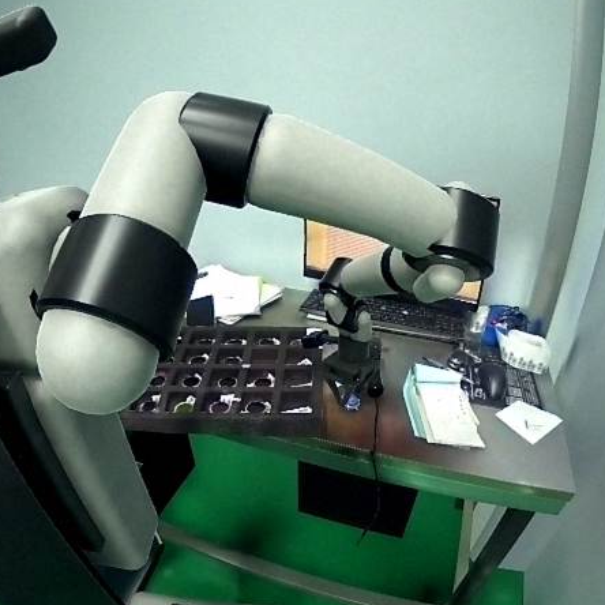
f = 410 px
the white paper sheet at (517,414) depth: 75.5 centimetres
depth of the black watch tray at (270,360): 91.7 centimetres
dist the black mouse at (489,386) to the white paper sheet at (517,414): 8.7 centimetres
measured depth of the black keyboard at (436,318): 106.6 centimetres
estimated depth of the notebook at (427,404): 77.6 centimetres
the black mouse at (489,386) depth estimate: 80.8 centimetres
